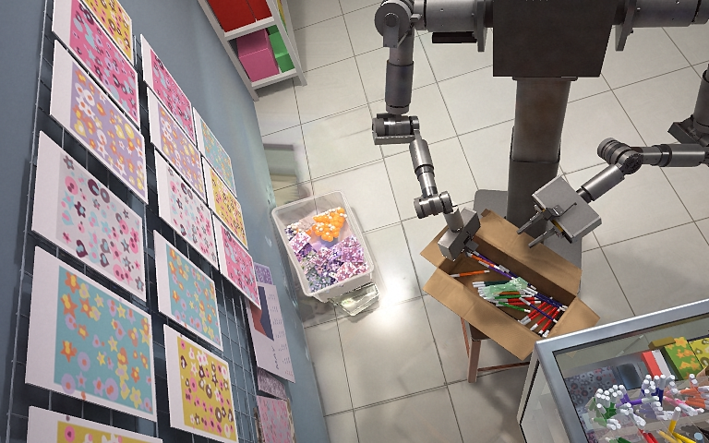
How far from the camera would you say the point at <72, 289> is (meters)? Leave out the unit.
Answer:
0.78
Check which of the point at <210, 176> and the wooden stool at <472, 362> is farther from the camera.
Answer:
wooden stool at <472, 362>
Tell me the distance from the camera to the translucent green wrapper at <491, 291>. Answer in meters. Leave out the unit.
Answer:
1.81
